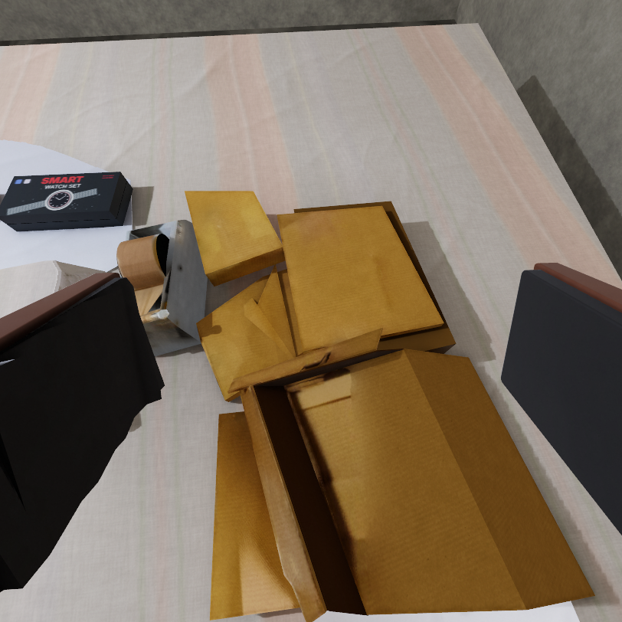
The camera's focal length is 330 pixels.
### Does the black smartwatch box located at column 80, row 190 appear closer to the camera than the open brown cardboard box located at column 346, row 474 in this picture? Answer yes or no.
no

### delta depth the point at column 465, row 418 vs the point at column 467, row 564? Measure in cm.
8.7 cm

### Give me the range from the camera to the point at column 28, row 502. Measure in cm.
4.4 cm

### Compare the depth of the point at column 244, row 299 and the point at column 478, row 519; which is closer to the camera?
the point at column 478, row 519

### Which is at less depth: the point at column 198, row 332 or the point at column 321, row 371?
the point at column 321, row 371

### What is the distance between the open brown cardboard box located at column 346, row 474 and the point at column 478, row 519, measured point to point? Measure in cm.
13.0 cm

